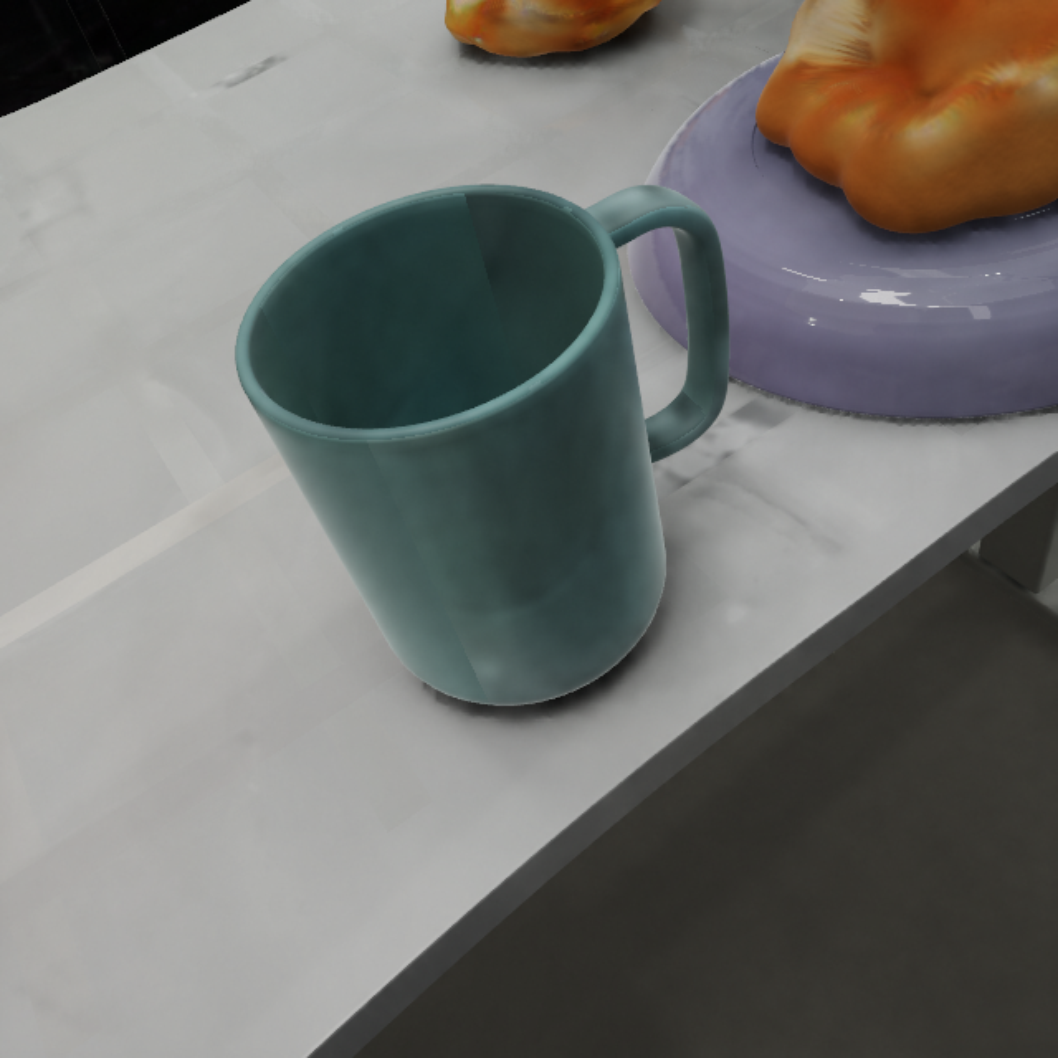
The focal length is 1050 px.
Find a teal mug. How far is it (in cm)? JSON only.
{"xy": [463, 359], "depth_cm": 25.8}
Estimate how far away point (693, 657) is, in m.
0.254
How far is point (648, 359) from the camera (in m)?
0.327
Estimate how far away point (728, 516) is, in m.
0.280
